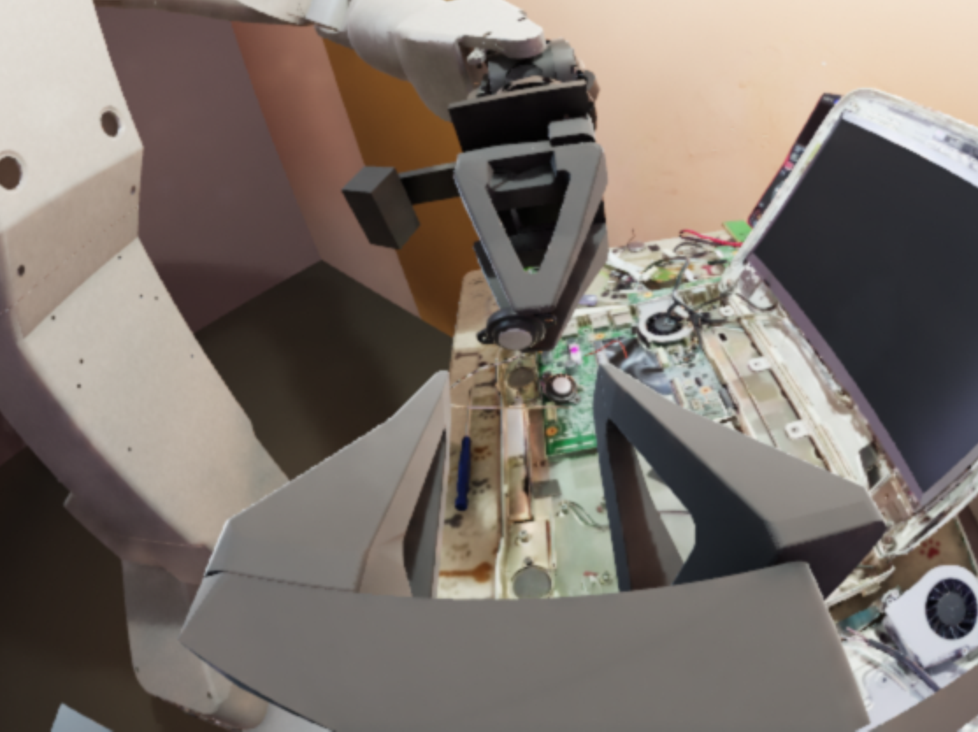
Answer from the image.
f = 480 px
**Question:** Would moving the gripper 7.2 cm in its pointing direction leave it still before the screwdriver at x=466, y=448? Write 1 for yes and 0 for no.
**Answer:** 1

**Question:** Gripper needs to go left or right to reach the screwdriver at x=466, y=448?
**Answer:** left

**Question:** Distance from the end of the fingers to point x=85, y=315, please.
**Answer:** about 40.4 cm

**Question:** distance left right from fingers to point x=35, y=229?
**Answer:** 32.8 cm to the left

**Question:** Calculate the gripper-frame translation, excluding approach, that aligns the gripper with point x=573, y=413.
**Answer:** 4.9 cm to the right and 13.6 cm down

**Question:** Given the gripper's current pointing direction, how far ahead of the fingertips is point x=35, y=229?
**Answer:** about 13.3 cm

**Question:** What's the image-vertical offset of the screwdriver at x=466, y=448 from the gripper's line in the wrist camera?
**Answer:** 15.8 cm down

